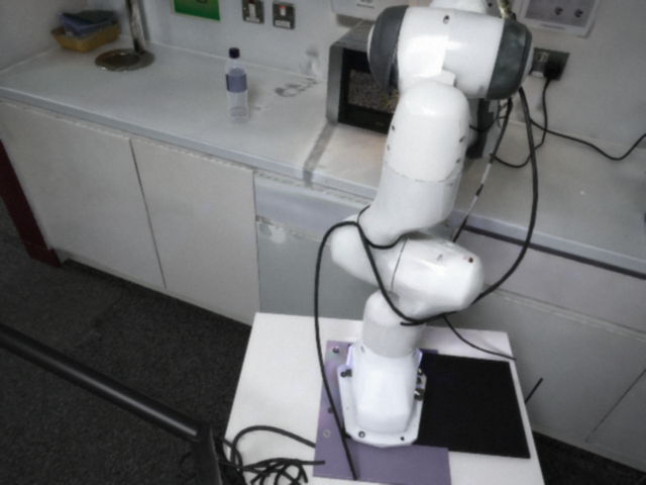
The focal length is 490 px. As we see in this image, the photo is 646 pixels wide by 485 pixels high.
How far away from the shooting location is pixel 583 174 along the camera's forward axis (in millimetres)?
1423

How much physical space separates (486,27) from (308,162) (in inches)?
32.45

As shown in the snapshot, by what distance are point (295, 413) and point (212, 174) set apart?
2.728 feet

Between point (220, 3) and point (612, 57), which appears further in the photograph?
point (220, 3)

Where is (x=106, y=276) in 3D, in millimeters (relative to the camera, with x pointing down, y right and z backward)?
(155, -995, -2246)

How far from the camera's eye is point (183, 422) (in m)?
0.526

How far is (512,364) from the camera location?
107.8 cm

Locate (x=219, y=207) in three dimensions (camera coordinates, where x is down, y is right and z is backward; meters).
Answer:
(-0.115, -0.340, -1.607)

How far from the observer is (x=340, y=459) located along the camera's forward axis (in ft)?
2.951

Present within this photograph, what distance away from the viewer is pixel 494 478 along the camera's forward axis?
889mm

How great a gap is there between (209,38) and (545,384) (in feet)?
5.639

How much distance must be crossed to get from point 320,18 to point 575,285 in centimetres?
118.1

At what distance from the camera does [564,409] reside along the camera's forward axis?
1.564 metres

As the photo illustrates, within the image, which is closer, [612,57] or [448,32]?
[448,32]

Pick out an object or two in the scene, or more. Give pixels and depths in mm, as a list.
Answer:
- cupboard door (211, 214): 1643 mm
- socket (560, 55): 1471 mm
- yellow-brown basket (69, 41): 1873 mm
- drawer (300, 214): 1486 mm
- base door (76, 186): 1834 mm
- water bottle (233, 69): 1433 mm

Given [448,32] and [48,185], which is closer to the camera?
[448,32]

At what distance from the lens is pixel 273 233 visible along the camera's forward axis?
5.190 feet

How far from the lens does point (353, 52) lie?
1396mm
